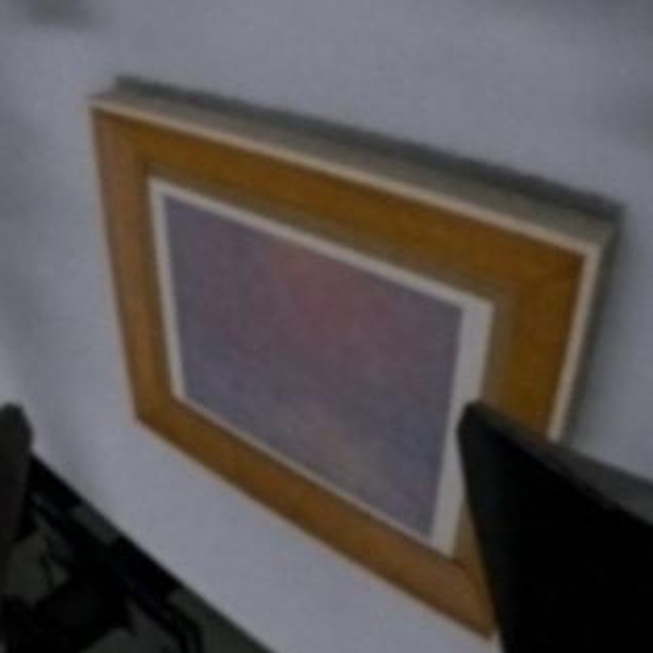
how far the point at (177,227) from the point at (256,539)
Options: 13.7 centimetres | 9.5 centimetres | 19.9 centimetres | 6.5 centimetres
19.9 centimetres

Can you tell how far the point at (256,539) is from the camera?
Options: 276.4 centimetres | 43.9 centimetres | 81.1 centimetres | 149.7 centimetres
43.9 centimetres

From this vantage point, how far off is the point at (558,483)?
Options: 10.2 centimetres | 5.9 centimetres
10.2 centimetres

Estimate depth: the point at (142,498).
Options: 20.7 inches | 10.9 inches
20.7 inches

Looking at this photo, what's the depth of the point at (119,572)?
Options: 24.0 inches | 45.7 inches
24.0 inches

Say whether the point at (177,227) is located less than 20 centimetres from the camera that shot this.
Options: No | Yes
No

